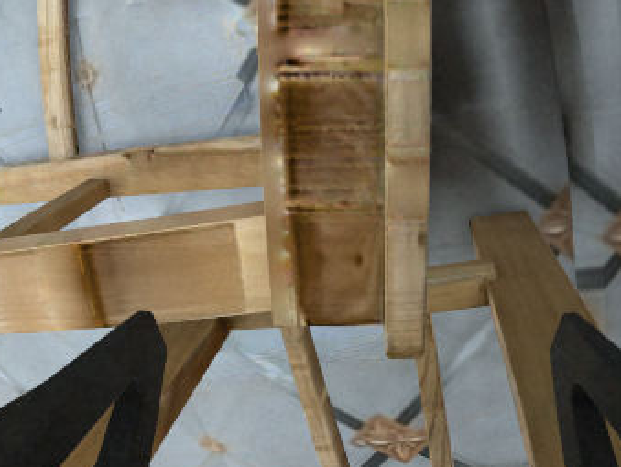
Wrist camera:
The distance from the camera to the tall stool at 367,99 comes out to 20.9 centimetres.
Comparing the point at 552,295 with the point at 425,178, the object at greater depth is the point at 552,295.
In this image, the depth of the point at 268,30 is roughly 20.2 centimetres.
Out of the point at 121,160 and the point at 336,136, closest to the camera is the point at 336,136.
